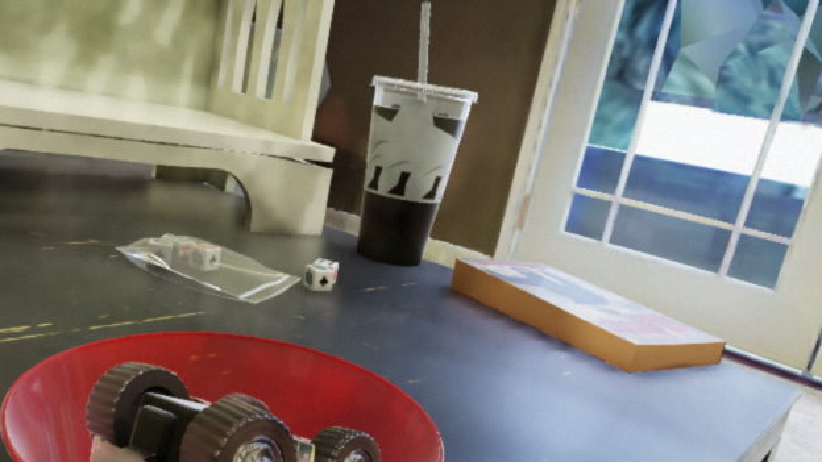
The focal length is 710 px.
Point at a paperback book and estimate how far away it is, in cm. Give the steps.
Pixel: (607, 340)
Opposite edges: (454, 262), (698, 366)
Apparent size = √((698 - 454)² + (366 - 262)²) = 265 px
Physical size ≈ 19.0 cm
Distance from the camera = focal length × physical size / apparent size = 710 × 19.0 / 265 = 50.9 cm
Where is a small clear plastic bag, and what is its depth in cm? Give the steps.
Pixel: (253, 279)
Opposite edges: (133, 242), (281, 292)
Apparent size = √((281 - 133)² + (292 - 242)²) = 156 px
Physical size ≈ 10.7 cm
Distance from the camera = focal length × physical size / apparent size = 710 × 10.7 / 156 = 48.7 cm
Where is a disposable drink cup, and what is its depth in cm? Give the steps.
Pixel: (394, 188)
Opposite edges: (395, 265), (423, 93)
Apparent size = √((423 - 395)² + (265 - 93)²) = 174 px
Physical size ≈ 14.9 cm
Distance from the camera = focal length × physical size / apparent size = 710 × 14.9 / 174 = 60.8 cm
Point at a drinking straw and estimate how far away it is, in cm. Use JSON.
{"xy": [424, 42], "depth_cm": 61.6}
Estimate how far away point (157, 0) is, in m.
0.797
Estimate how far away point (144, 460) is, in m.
0.175
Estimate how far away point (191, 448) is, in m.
0.166
